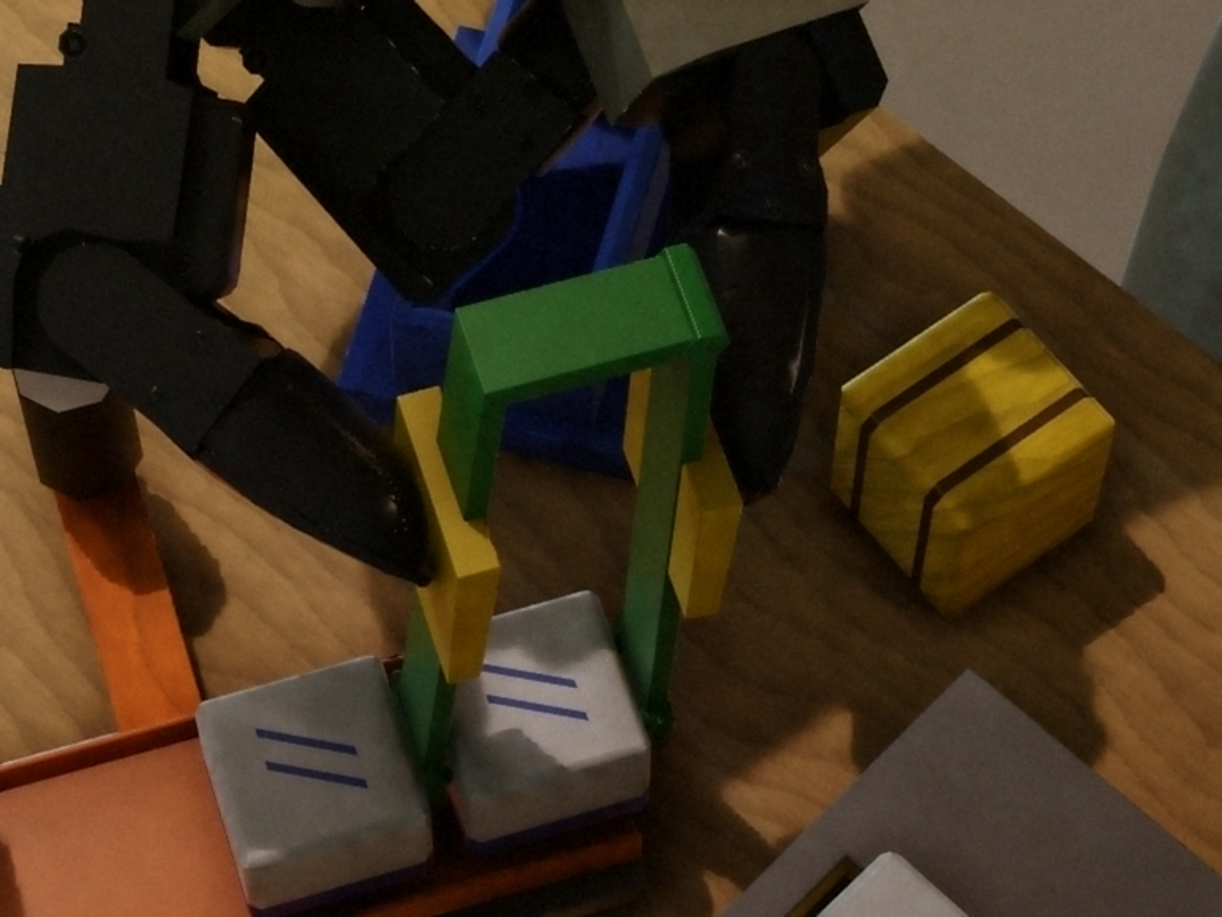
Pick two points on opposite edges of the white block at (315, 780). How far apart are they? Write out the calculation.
True size ≈ 3.1 cm
Endpoints: (285, 678), (349, 896)
Apparent size = sqrt((349 - 285)^2 + (896 - 678)^2) = 227 px
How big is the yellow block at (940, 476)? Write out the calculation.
True size ≈ 3.8 cm
Endpoints: (873, 536), (1064, 367)
Apparent size = sqrt((1064 - 873)^2 + (536 - 367)^2) = 255 px
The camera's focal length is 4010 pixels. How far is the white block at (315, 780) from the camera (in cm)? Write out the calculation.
Distance = focal length * true size / apparent size = 4010 * 3.1 / 227 = 54.8 cm
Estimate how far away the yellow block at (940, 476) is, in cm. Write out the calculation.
Distance = focal length * true size / apparent size = 4010 * 3.8 / 255 = 59.8 cm
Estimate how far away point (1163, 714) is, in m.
0.569
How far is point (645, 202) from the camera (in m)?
0.579
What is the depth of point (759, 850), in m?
0.558
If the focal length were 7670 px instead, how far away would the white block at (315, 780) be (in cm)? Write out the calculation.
Distance = focal length * true size / apparent size = 7670 * 3.1 / 227 = 104.7 cm
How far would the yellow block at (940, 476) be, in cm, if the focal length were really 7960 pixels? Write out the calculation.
Distance = focal length * true size / apparent size = 7960 * 3.8 / 255 = 118.6 cm
